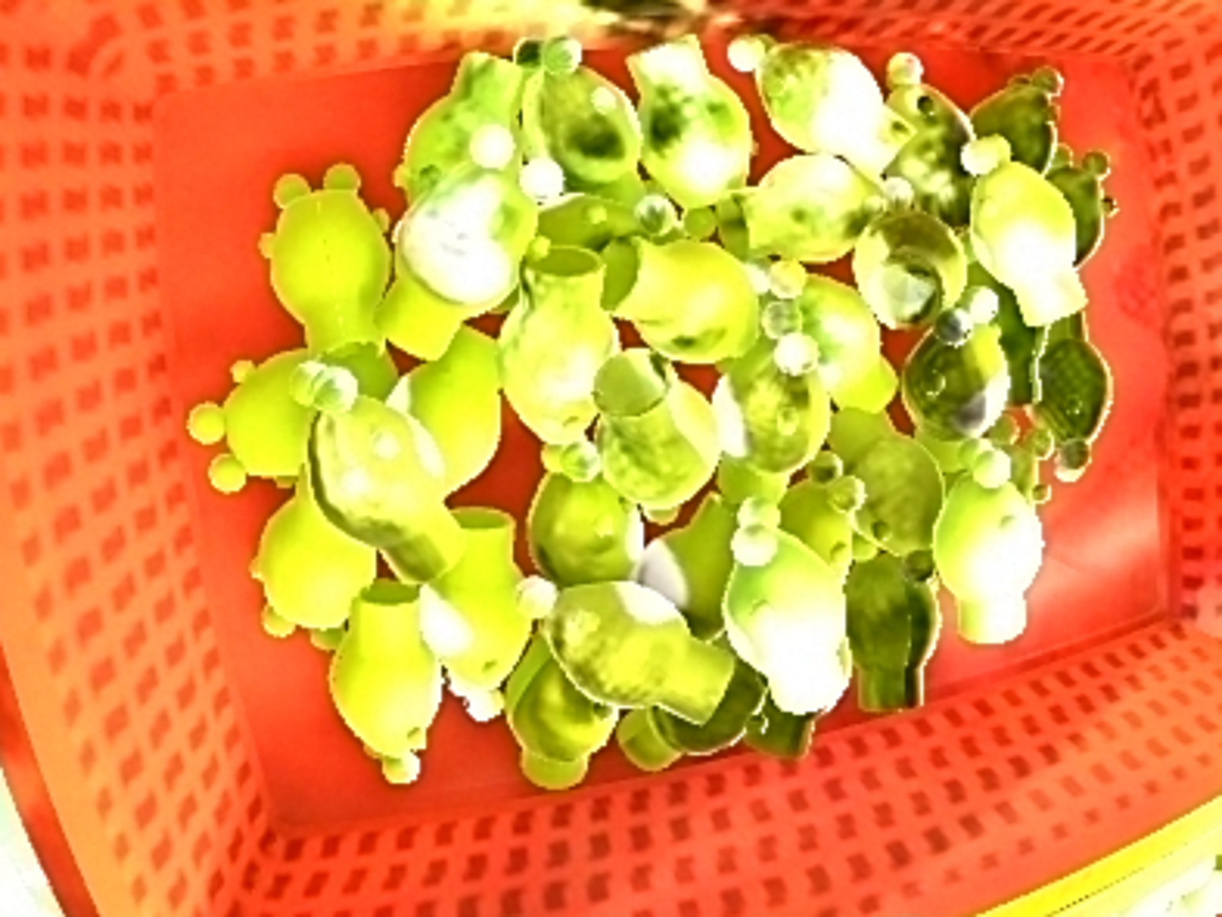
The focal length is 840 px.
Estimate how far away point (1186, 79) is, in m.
0.257
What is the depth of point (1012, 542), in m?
0.212
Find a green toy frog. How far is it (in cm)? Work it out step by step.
Pixel: (775, 576)
Edge pixels: (721, 604), (844, 604)
Size in the image = 844 - 721 = 123 px
Real size: about 3.1 cm
Depth = focal length * real size / size in the image = 840 * 3.1 / 123 = 21.2 cm
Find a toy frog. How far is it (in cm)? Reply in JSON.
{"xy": [791, 390], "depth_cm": 20.6}
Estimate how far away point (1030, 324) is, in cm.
23.5
